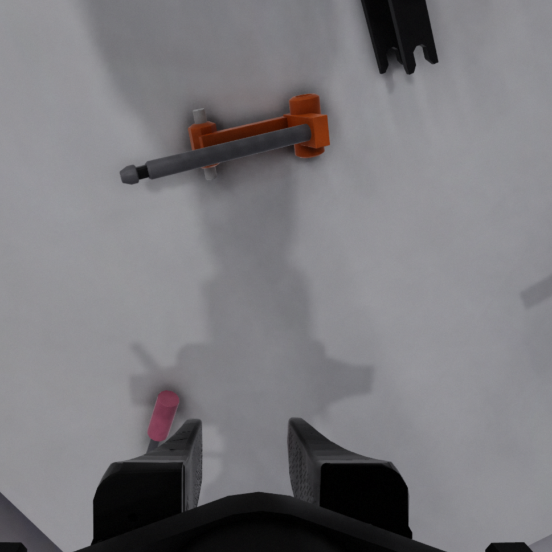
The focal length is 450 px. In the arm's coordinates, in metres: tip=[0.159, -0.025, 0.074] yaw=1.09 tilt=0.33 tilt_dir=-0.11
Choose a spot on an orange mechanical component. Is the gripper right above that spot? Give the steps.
Orange mechanical component: at (285, 130)
Spot straight below the gripper: (222, 338)
Gap right in the image ≈ 0.026 m
Gap up in the image ≈ 0.127 m
Image right, in the arm's axes = (cos(yaw), sin(yaw)) = (cos(1.09), sin(1.09)) = (0.462, 0.887)
Image up, in the arm's axes = (-sin(yaw), cos(yaw)) = (-0.887, 0.462)
Move = gap right × image right + gap up × image up = 0.026 × (0.462, 0.887) + 0.127 × (-0.887, 0.462) = (-0.101, 0.082) m
Goal = tip + move = (0.159, -0.025) + (-0.101, 0.082) = (0.058, 0.057) m
Length of the move = √((-0.101)² + 0.082²) = 0.130 m
Lined up (within 0.02 m)? 0.130 ≥ 0.02, so no
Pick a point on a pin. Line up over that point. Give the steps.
Pin: at (164, 415)
Spot straight below the gripper: (222, 338)
Gap right in the image ≈ -0.037 m
Gap up in the image ≈ -0.040 m
Image right, in the arm's axes = (cos(yaw), sin(yaw)) = (cos(1.09), sin(1.09)) = (0.462, 0.887)
Image up, in the arm's axes = (-sin(yaw), cos(yaw)) = (-0.887, 0.462)
Move = gap right × image right + gap up × image up = -0.037 × (0.462, 0.887) + (-0.040) × (-0.887, 0.462) = (0.018, -0.051) m
Goal = tip + move = (0.159, -0.025) + (0.018, -0.051) = (0.177, -0.076) m
Length of the move = √(0.018² + (-0.051)²) = 0.054 m
Lined up before moving (within 0.02 m)? 0.054 ≥ 0.02, so no
